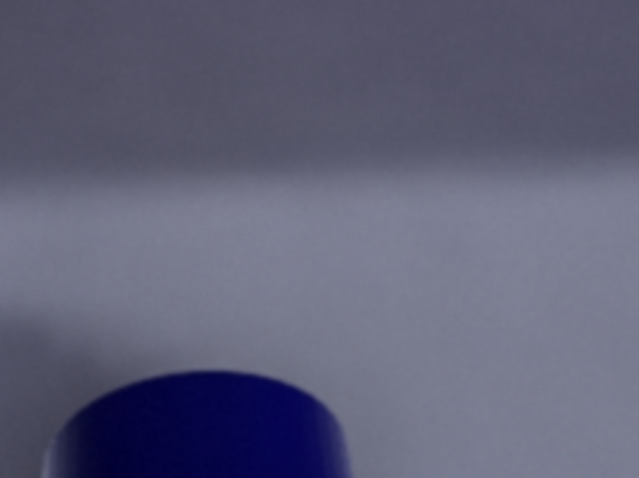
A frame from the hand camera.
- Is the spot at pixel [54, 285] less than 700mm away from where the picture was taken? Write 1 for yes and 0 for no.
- 1
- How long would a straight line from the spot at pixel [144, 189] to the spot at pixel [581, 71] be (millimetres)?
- around 76mm
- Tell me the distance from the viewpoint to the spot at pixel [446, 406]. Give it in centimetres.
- around 28.4cm
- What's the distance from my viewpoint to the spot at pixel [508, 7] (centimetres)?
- around 33.7cm
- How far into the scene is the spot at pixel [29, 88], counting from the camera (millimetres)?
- around 317mm
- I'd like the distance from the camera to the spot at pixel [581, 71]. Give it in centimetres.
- around 32.9cm
